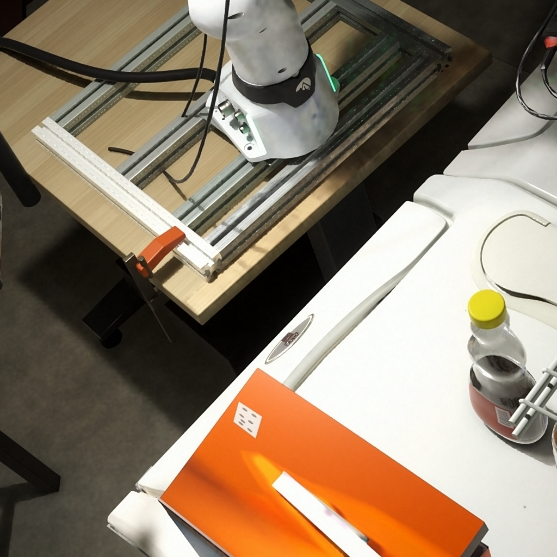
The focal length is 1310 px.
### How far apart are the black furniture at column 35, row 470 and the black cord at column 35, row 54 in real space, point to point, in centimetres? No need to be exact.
91 cm.

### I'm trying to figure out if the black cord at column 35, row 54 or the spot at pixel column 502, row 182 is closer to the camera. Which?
The spot at pixel column 502, row 182.

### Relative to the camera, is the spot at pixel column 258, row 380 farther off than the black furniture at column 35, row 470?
No.

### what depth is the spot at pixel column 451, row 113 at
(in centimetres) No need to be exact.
306 cm.

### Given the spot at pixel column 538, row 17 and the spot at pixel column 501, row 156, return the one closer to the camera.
The spot at pixel column 501, row 156.

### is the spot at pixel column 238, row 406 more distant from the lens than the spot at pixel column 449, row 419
No.

